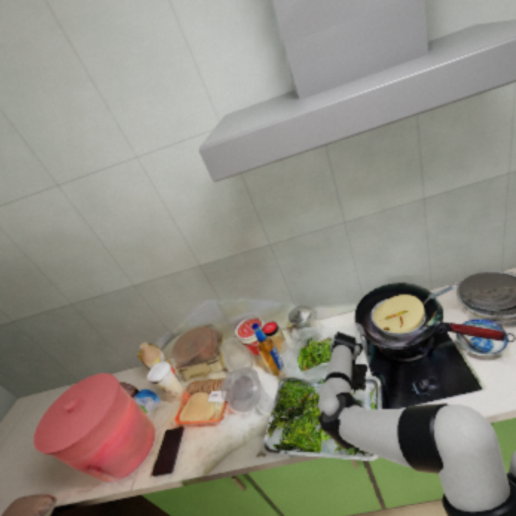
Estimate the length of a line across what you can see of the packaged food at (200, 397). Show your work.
True size ~ 17.1 cm
Edges: (199, 380), (202, 422)
Size in pixels = sqrt((202 - 199)**2 + (422 - 380)**2) = 42 px
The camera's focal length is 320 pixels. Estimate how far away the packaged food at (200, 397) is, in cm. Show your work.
Distance = focal length * true size / size in pixels = 320 * 17.1 / 42 = 130.3 cm
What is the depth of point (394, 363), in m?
1.193
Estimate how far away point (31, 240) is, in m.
1.201
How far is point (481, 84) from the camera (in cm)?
62.2
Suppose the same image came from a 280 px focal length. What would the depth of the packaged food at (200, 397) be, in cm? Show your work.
Distance = focal length * true size / size in pixels = 280 * 17.1 / 42 = 114.0 cm
